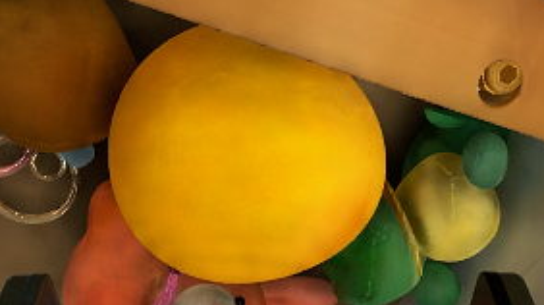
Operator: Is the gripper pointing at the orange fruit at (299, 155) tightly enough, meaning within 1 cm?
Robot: nope
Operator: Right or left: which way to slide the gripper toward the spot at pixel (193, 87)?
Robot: left
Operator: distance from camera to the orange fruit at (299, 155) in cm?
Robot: approximately 12 cm
